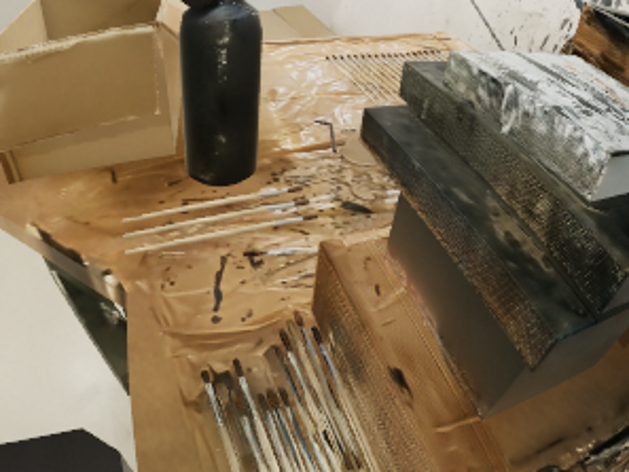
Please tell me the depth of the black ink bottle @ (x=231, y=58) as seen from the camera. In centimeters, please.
22.4 centimeters
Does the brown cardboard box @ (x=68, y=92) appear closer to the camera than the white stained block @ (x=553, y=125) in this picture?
No
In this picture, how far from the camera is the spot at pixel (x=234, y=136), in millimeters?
252 millimeters
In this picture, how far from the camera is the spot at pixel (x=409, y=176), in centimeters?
21.1 centimeters
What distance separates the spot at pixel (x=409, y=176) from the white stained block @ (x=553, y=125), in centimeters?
7.2 centimeters
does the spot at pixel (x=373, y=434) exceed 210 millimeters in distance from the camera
Yes
